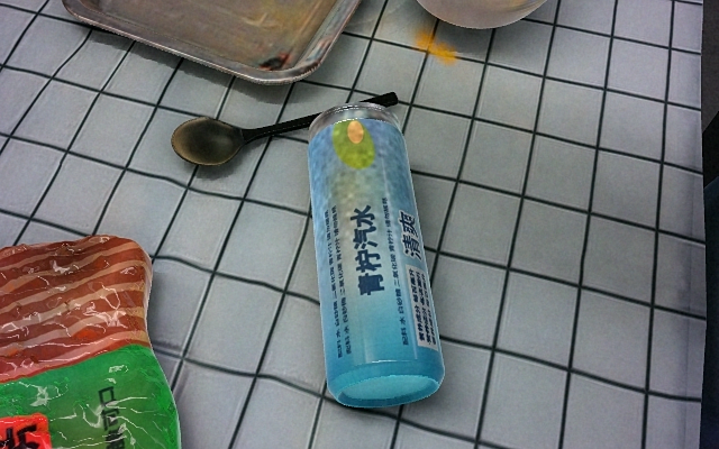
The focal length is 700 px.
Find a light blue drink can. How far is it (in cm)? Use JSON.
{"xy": [356, 137], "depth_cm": 34.7}
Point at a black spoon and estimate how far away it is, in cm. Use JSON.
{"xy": [193, 140], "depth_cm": 40.2}
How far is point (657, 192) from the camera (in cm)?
39.9
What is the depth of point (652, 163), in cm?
40.9
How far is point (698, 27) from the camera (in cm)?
46.7
